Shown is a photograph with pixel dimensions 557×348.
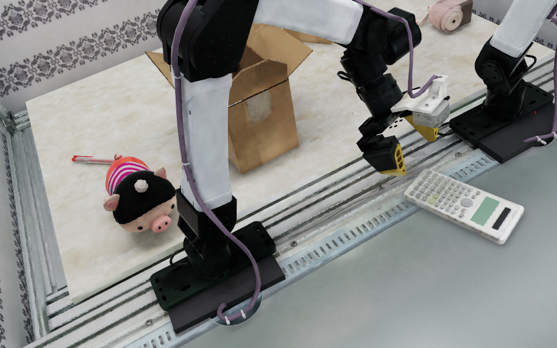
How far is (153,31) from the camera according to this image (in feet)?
4.279

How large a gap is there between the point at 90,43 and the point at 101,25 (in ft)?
0.185

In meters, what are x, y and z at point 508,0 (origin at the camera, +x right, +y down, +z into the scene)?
(0.568, -0.429, 1.161)

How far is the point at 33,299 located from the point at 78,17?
71.7cm

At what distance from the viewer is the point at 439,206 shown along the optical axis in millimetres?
768

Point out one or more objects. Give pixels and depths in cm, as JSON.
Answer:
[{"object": "plush doll", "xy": [131, 193], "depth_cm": 76.8}, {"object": "pink desk accessory", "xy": [456, 18], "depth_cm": 112.2}, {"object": "white calculator", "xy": [498, 219], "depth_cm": 73.1}]

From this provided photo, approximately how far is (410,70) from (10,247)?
2.588 ft

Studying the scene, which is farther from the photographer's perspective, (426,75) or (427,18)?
(427,18)

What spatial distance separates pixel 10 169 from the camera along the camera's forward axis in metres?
1.135

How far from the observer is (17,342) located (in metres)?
0.733

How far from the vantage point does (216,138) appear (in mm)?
588

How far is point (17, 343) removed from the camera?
729 mm

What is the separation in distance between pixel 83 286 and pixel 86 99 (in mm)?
589

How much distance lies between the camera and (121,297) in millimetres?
760

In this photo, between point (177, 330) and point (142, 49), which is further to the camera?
point (142, 49)

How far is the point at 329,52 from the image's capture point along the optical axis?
3.861ft

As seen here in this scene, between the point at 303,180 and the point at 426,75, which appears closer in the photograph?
the point at 303,180

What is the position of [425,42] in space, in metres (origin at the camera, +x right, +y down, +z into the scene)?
(0.357, -0.320, 1.141)
